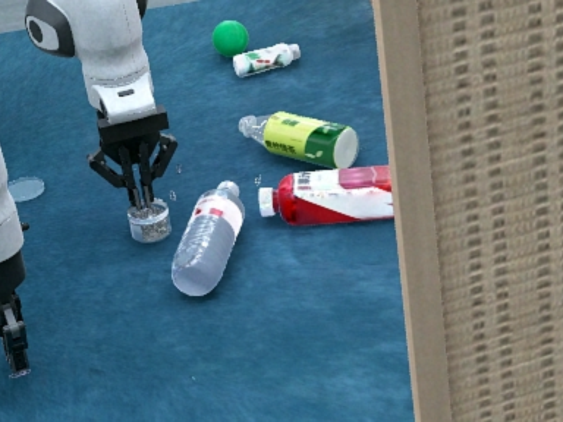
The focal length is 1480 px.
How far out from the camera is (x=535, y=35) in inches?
44.36

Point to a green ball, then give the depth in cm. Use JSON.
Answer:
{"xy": [226, 43], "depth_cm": 252.8}

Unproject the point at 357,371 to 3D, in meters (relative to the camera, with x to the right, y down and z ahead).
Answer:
(0.091, 0.193, 1.771)

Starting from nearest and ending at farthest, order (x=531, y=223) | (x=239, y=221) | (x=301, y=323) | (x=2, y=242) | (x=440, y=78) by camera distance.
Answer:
(x=440, y=78) < (x=531, y=223) < (x=2, y=242) < (x=301, y=323) < (x=239, y=221)

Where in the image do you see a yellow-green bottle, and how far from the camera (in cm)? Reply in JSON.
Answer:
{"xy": [271, 129], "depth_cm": 220.5}

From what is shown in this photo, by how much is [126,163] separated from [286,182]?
223 mm

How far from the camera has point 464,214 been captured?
1185mm

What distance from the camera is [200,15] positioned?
2734mm

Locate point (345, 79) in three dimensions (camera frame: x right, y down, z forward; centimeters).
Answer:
(10.5, -21.6, 243.6)

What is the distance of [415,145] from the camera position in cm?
112.9

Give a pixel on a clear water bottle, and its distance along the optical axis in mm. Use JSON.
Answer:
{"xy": [201, 248], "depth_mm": 1925}

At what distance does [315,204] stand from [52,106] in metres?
0.648

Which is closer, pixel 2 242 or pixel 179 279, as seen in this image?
pixel 2 242

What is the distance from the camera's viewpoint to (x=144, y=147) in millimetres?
2013

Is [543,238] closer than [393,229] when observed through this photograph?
Yes

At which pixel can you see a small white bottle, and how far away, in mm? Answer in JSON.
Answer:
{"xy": [274, 56], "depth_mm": 2479}

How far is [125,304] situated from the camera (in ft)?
6.408

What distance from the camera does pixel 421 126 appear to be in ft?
3.684

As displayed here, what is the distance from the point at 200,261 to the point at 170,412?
23.9 cm

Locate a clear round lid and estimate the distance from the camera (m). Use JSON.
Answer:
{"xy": [27, 186], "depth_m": 2.255}

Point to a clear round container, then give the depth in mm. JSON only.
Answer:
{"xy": [154, 232], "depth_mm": 2067}

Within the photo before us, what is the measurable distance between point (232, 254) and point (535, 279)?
0.832 metres

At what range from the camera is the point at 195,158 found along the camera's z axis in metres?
2.268
